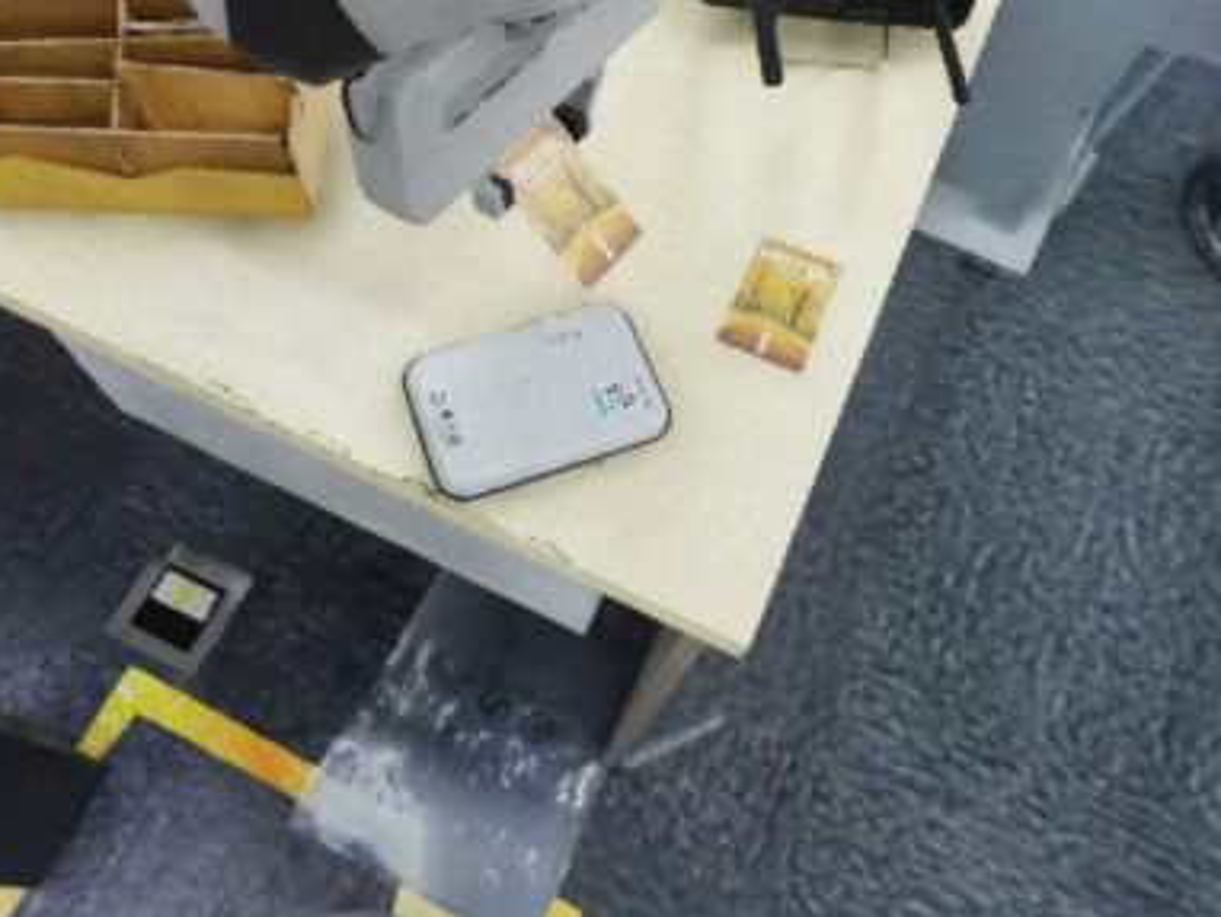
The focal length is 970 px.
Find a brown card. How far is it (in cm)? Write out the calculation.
Position in the image: (759, 308)
Opposite edges: (738, 286), (823, 321)
Size in pixels = √((823 - 738)² + (321 - 286)²) = 92 px
Real size ≈ 5.4 cm
Depth = focal length × real size / size in pixels = 970 × 5.4 / 92 = 56.9 cm
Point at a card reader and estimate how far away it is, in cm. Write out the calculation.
Position in the image: (497, 426)
Opposite edges: (419, 436), (648, 363)
Size in pixels = √((648 - 419)² + (436 - 363)²) = 240 px
Real size ≈ 13.1 cm
Depth = focal length × real size / size in pixels = 970 × 13.1 / 240 = 52.9 cm
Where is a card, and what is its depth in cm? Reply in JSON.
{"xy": [580, 244], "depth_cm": 52.8}
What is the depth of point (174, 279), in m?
0.58
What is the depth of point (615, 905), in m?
1.08
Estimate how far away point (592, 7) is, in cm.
45.9
